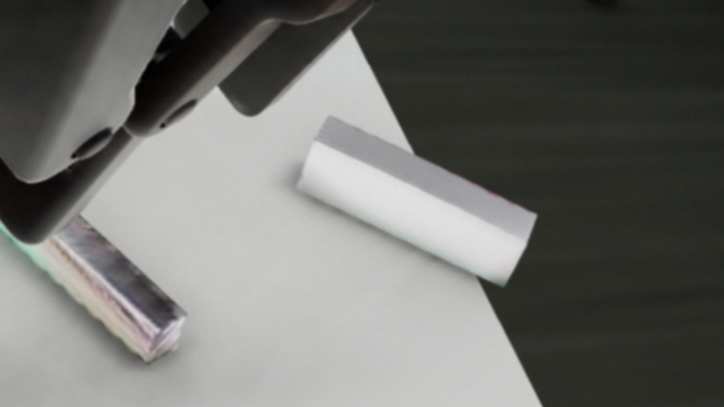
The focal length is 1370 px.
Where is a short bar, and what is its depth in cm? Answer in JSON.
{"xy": [468, 225], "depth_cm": 33.6}
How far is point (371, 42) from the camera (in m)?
1.784
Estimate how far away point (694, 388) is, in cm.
146.2
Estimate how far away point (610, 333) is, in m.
1.491
